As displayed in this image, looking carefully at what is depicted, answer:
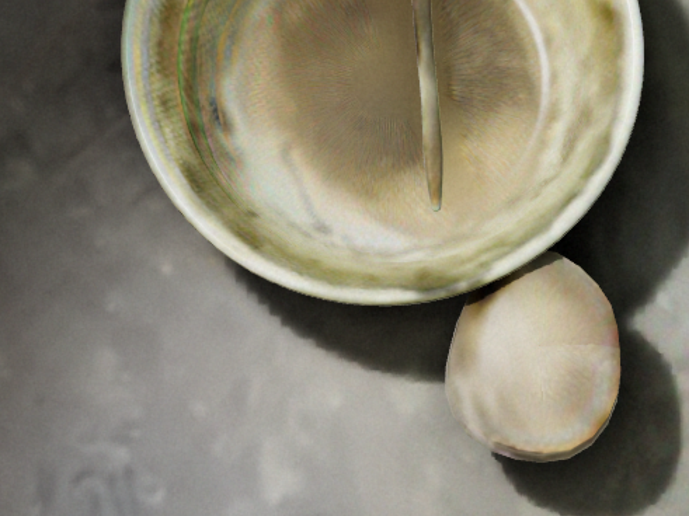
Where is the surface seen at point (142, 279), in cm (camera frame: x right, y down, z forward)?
(-2.8, 0.3, 55.4)

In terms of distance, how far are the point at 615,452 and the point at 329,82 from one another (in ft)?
0.209

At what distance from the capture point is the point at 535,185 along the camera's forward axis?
545 millimetres

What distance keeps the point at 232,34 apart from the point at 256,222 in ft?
0.097

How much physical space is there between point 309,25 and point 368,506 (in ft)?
0.218

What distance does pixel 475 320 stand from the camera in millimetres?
532

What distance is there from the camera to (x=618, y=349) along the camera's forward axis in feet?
1.745

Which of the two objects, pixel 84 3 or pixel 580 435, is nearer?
pixel 580 435

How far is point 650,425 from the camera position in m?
0.548

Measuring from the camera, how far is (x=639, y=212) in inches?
21.84

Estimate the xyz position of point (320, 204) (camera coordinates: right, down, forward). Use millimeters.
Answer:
(-3, -7, 548)

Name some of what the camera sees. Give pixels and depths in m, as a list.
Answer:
- thin rod (428,83): 0.545 m

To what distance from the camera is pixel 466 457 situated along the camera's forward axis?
21.55 inches

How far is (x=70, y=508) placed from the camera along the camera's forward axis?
54.7cm

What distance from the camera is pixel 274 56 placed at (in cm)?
55.3
